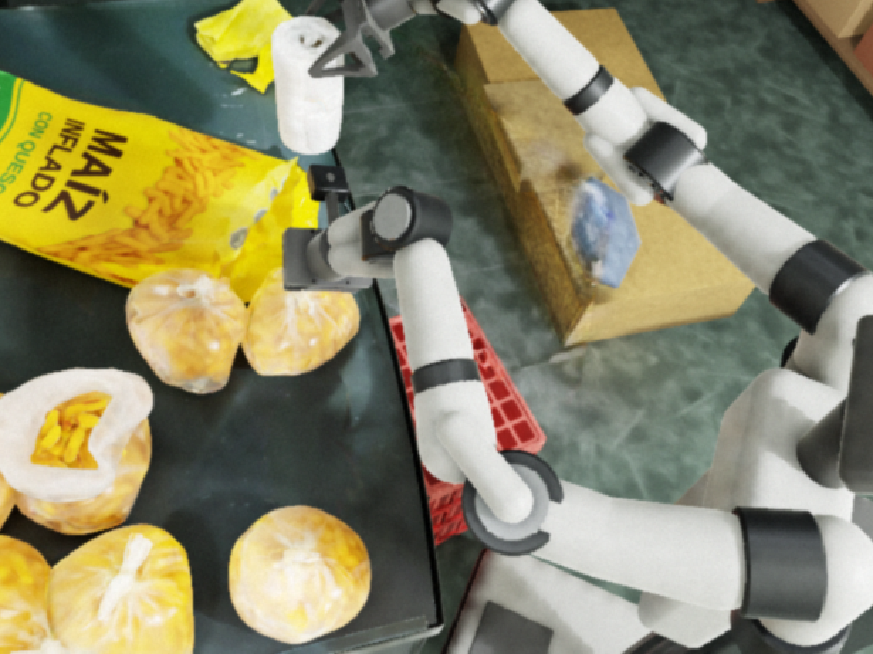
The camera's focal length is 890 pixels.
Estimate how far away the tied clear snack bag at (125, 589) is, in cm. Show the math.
Real size ≈ 14.2 cm
Edge pixels: (48, 589), (191, 589)
Size in the image = 191 − 48 = 143 px
Distance = focal length × real size / size in the image = 890 × 14.2 / 143 = 88.4 cm
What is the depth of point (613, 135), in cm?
102.7
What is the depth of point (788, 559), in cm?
70.1
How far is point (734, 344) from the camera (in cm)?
259.6
